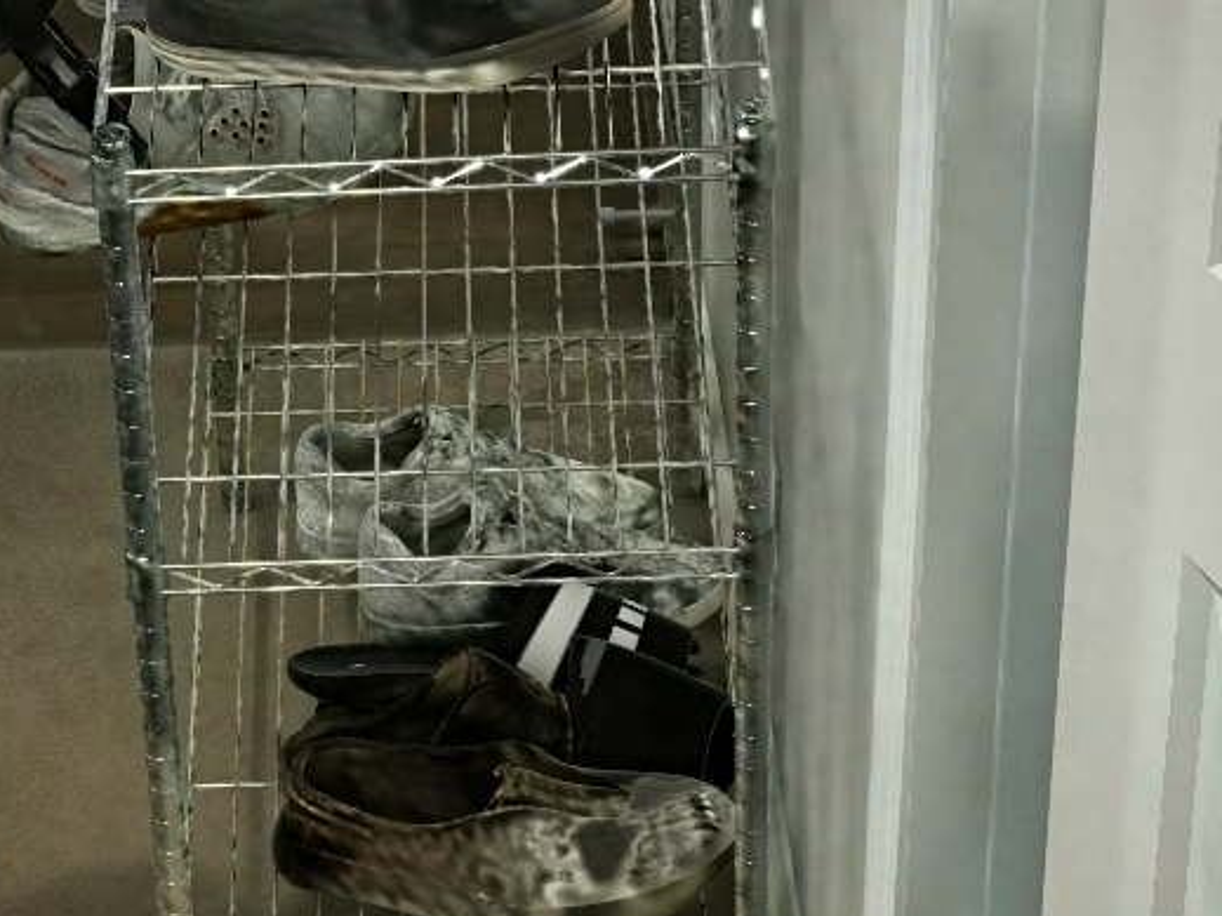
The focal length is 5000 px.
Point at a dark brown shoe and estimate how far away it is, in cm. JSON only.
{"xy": [575, 855], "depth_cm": 340.5}
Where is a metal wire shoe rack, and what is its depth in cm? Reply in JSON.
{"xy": [125, 316], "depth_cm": 297.9}
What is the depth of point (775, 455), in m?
3.615
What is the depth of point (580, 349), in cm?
432.1
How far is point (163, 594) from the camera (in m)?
3.098
